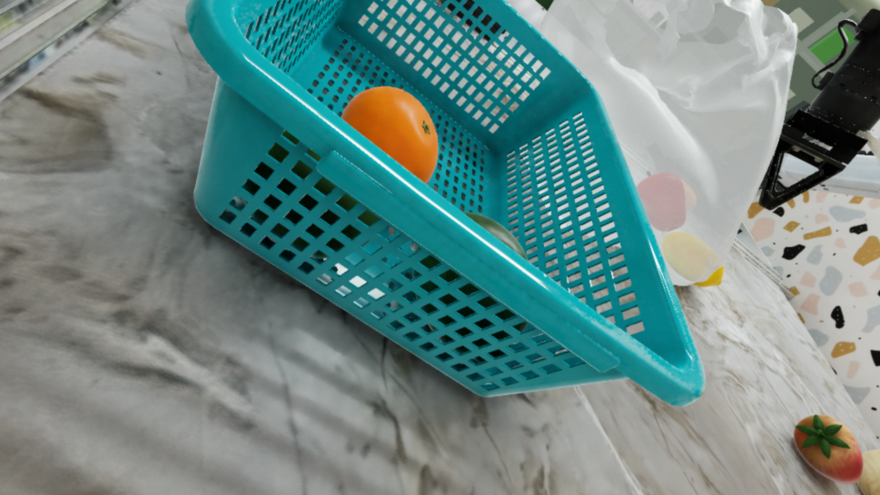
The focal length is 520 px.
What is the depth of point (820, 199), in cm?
112.1
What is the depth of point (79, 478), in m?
0.159
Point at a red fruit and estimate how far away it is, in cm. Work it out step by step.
Location: (828, 436)
Edges: (812, 467), (849, 429)
Size in the image = √((849 − 812)² + (467 − 429)²) = 53 px
Actual size ≈ 5.4 cm
Distance from the camera = focal length × actual size ÷ size in the image = 520 × 5.4 ÷ 53 = 53.0 cm
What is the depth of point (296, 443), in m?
0.209
